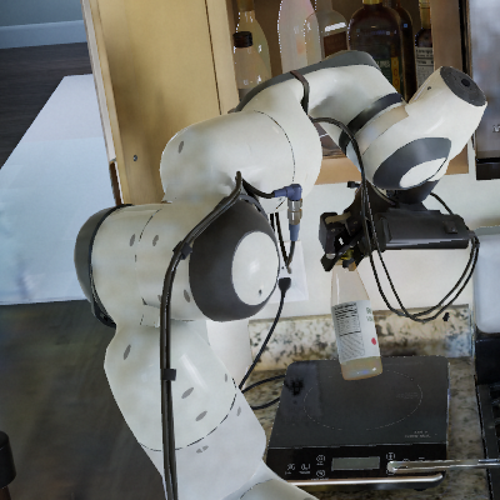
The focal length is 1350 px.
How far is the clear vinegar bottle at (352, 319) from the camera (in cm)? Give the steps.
True size ≈ 5.4 cm
Edge pixels: (332, 323), (372, 316)
Apparent size = sqrt((372 - 332)^2 + (323 - 316)^2) = 41 px
Distance from the camera = focal length * true size / apparent size = 1350 * 5.4 / 41 = 177.8 cm
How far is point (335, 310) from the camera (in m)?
1.812
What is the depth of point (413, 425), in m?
2.215
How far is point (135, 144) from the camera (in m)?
1.766
